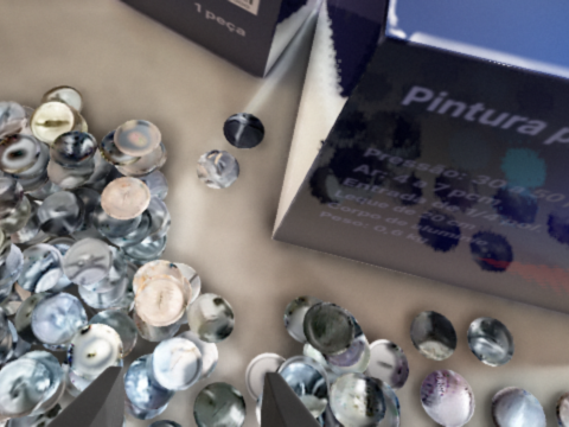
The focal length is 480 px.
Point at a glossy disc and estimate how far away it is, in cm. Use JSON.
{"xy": [40, 260], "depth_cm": 19.7}
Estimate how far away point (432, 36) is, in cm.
9.7
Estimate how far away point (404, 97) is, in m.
0.111
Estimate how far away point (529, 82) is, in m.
0.099
